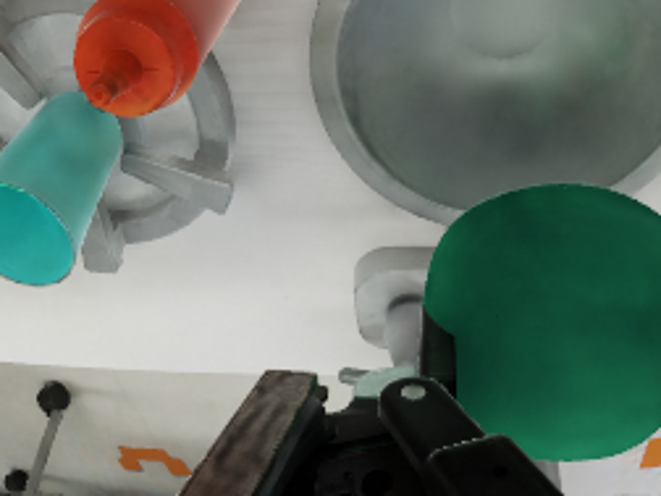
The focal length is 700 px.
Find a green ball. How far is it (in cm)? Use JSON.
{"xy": [565, 342], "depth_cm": 12.8}
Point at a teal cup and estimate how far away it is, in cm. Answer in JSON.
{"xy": [24, 221], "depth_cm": 24.6}
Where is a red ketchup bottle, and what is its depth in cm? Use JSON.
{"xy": [127, 30], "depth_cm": 15.7}
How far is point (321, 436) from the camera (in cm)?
10.7
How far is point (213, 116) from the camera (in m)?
0.27
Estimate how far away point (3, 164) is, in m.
0.21
